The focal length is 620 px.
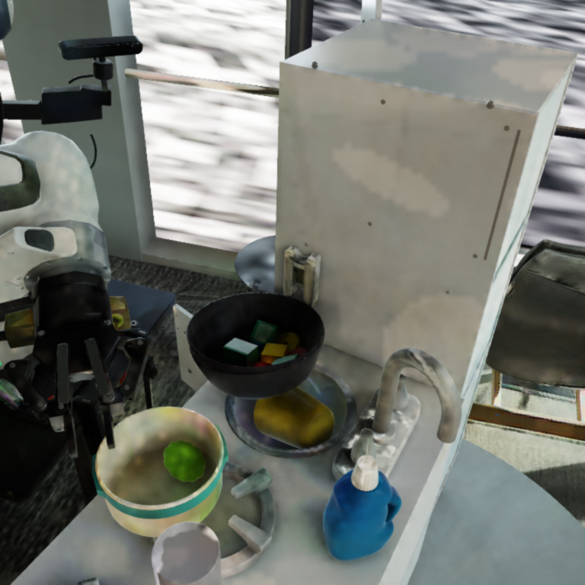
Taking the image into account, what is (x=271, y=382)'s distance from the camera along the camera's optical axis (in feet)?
2.353

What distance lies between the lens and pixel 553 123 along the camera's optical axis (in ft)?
2.614

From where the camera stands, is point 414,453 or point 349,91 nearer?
point 349,91

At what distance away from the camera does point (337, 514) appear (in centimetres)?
57.6

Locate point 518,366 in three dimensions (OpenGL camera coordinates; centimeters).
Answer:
(75.7, -24.9, -206.4)

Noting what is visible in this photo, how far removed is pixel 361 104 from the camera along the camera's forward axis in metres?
0.662

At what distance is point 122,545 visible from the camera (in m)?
0.619

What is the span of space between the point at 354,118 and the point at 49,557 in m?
0.550

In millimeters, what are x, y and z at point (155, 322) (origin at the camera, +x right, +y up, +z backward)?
(-314, -69, -1408)

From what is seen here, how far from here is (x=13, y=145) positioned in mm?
657

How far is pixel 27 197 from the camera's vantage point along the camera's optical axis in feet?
2.032

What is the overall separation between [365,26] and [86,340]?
55.3 cm

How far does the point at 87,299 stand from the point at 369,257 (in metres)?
0.337

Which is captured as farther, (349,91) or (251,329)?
(251,329)

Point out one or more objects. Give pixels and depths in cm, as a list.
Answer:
- blue bottle [350,510]: 56.3 cm
- yellow block [270,353]: 79.5 cm
- black bowl [277,386]: 72.8 cm
- toy lettuce [184,468]: 62.9 cm
- green block [265,336]: 82.2 cm

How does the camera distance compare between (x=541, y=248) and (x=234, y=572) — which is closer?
(x=234, y=572)

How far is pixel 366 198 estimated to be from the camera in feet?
2.356

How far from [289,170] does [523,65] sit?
0.295 metres
